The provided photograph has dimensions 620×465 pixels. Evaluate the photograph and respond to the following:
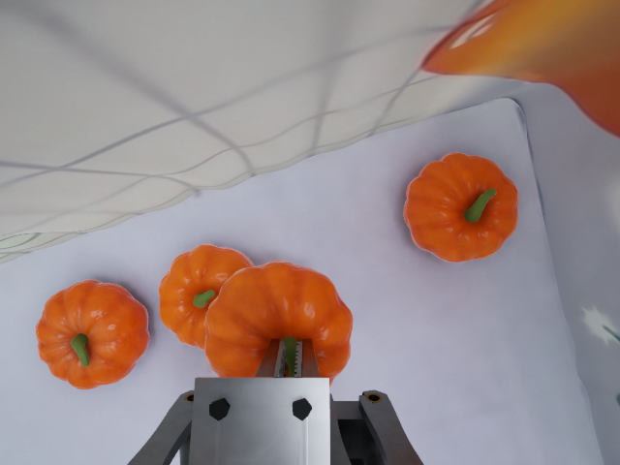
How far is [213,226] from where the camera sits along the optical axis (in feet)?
1.098

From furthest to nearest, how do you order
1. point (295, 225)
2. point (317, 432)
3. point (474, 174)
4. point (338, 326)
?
1. point (295, 225)
2. point (474, 174)
3. point (338, 326)
4. point (317, 432)

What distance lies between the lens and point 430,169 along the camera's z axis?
29.0cm

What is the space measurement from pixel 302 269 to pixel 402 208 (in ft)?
0.482

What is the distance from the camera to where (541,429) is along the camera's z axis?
33.9 cm

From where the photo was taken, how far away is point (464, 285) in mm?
334

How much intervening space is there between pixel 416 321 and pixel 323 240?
0.352 feet

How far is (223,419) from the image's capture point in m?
0.075

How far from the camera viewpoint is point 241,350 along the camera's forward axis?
0.669ft

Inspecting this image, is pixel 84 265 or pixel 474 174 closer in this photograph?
pixel 474 174

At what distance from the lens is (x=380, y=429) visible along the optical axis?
122mm

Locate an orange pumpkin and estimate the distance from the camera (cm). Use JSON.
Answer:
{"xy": [85, 352], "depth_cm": 28.5}

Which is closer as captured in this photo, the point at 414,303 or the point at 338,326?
the point at 338,326

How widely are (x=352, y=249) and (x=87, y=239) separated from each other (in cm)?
23.1

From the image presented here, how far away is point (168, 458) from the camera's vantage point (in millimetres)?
111

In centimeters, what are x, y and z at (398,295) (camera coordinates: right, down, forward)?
(7.7, 5.5, 33.5)

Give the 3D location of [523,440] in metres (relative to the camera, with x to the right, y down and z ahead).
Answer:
(0.188, 0.183, 0.339)

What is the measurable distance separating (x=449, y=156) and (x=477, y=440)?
0.249m
